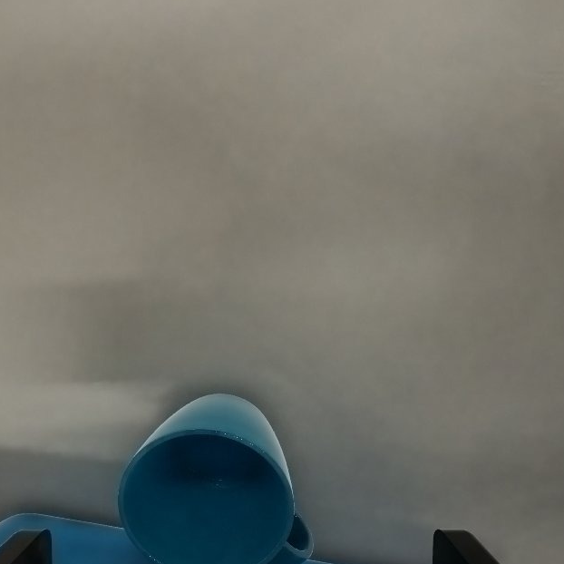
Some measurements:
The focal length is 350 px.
How much up or down, in end-effector terms, separates the jaws' aim from the surface at column 363, row 35? Use inches.

Up: 5.8 inches

If the jaws kept going straight ahead, would they pass within 0.4 inches of the blue mug?

No

Going 6.1 inches along the direction the fingers point: short of the blue mug still?

No

From the wrist camera, does the surface at column 363, row 35 show up left or right of the gripper?

Right

How far forward, along the gripper's axis, is the surface at column 363, row 35 from the tips of the jaws? Use inches.

About 1.7 inches

